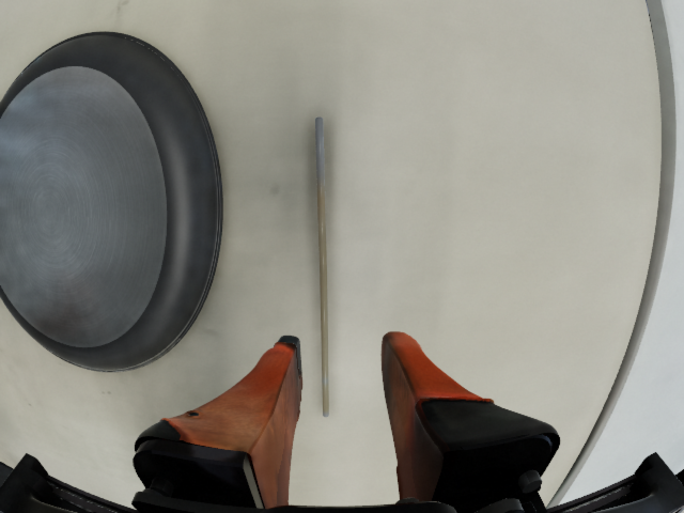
Under 400 millimetres from the camera, pixel 121,348? -> yes
Quick one: depth of pixel 275,439? Answer in mm. -> Maybe 69 millimetres.
What's nearer the camera in this picture, the metal plate at 83,295 or pixel 48,423? -> The metal plate at 83,295 is nearer the lens.
Estimate the distance between the camera and pixel 668,231. Answer in mm. -> That's 196 millimetres.
